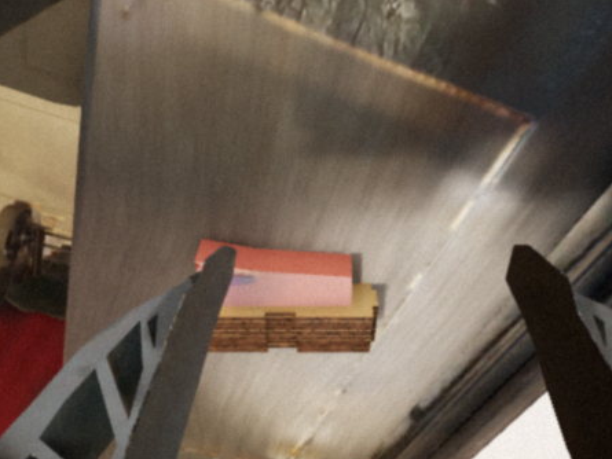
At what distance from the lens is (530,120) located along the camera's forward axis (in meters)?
0.181

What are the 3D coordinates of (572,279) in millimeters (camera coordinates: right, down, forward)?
(113, 21, 202)

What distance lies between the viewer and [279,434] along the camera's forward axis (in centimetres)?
33.0

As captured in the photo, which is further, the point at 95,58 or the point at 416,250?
the point at 416,250

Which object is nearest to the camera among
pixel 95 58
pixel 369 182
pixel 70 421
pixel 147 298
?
pixel 70 421

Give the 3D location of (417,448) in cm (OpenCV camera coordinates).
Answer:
(6.7, 13.2, 29.3)

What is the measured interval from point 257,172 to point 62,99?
88.8cm

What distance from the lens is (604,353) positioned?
0.298 feet

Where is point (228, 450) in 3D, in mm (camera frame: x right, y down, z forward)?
(-53, 153, 344)

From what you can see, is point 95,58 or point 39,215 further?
point 39,215

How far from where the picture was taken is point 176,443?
10.3 centimetres

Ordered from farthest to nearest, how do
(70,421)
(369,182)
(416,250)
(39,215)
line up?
1. (39,215)
2. (416,250)
3. (369,182)
4. (70,421)

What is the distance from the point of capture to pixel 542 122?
0.181 metres

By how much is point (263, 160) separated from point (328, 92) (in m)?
0.038

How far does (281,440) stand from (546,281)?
269mm

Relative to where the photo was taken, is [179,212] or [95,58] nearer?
[95,58]

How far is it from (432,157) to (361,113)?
0.035 metres

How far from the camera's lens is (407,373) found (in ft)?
0.925

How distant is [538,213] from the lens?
8.16 inches

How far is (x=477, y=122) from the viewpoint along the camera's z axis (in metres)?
0.182

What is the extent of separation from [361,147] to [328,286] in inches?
2.55

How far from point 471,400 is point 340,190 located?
0.142m

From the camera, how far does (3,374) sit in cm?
119.0
